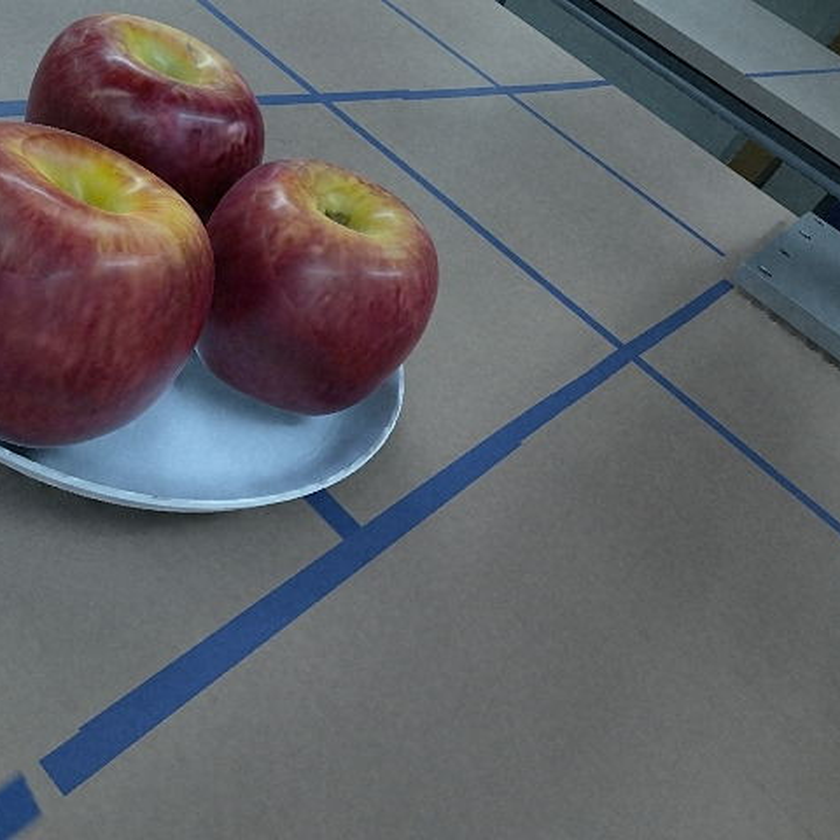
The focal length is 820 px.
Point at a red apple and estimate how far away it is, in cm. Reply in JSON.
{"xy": [338, 273], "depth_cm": 23.3}
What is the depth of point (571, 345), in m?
0.414
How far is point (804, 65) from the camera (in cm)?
169.7
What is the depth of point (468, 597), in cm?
26.4
